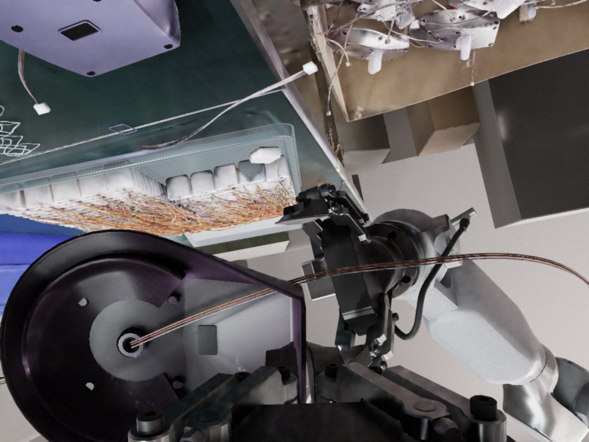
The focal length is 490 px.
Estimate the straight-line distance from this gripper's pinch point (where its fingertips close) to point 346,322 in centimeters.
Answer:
14.0

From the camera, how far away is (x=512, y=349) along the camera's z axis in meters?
0.564

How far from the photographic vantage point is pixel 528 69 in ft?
4.859

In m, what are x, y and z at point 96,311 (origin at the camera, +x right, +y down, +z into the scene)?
(-0.094, 0.043, 0.234)

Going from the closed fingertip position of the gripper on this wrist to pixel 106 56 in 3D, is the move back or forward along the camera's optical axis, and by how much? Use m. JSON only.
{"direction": "forward", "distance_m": 0.032}

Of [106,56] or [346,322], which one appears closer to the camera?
[106,56]

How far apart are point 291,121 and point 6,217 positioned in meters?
0.460

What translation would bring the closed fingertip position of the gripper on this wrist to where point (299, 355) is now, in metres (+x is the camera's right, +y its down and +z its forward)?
(0.000, 0.004, -0.002)

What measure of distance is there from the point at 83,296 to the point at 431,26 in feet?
2.374

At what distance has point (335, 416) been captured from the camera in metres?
0.130

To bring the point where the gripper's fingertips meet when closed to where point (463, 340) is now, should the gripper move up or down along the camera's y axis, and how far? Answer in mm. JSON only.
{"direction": "down", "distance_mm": 78}

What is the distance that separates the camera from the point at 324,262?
0.500 m

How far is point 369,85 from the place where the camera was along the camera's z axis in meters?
0.923

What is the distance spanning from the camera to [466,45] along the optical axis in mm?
783

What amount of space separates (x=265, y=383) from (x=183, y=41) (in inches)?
9.67

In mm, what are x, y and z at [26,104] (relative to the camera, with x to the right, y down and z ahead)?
(-196, -85, 361)

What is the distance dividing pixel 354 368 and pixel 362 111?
822 mm

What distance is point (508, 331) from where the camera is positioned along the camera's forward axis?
0.564 meters

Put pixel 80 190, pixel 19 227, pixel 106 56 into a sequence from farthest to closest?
1. pixel 19 227
2. pixel 80 190
3. pixel 106 56

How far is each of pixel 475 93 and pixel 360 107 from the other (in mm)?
1213

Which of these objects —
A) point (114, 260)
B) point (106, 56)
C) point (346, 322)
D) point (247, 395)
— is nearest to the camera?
point (247, 395)

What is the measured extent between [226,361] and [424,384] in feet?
0.424

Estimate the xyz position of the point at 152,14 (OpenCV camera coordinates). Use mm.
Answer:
(-68, -99, 236)

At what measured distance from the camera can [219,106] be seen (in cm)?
44.1

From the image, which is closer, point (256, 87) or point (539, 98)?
point (256, 87)

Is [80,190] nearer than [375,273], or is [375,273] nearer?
[375,273]

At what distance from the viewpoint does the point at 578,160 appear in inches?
56.39
